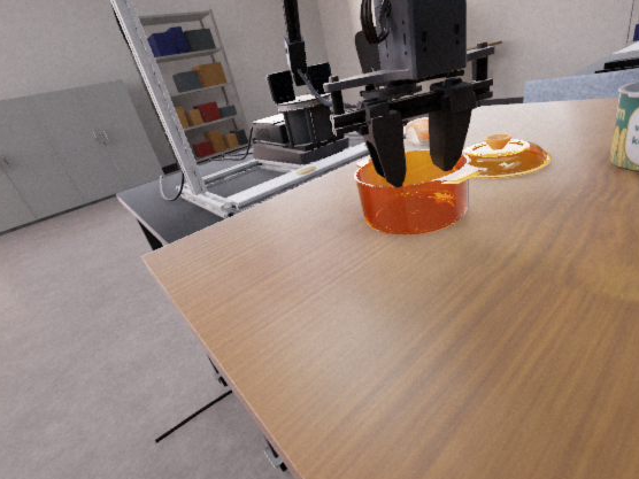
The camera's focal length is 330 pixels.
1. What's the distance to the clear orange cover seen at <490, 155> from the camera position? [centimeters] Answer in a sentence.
It's 28.8 cm away.
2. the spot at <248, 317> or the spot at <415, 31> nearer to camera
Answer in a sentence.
The spot at <415, 31> is nearer the lens.
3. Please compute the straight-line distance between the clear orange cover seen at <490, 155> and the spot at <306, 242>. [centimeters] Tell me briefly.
Roughly 18.5 cm.
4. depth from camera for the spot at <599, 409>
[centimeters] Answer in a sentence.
I'd say 10.3 cm.
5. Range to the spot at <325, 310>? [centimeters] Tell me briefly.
18.0 cm from the camera.
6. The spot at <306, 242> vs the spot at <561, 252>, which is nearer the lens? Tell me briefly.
Looks like the spot at <561, 252>.
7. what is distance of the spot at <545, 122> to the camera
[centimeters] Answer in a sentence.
It's about 40.2 cm away.
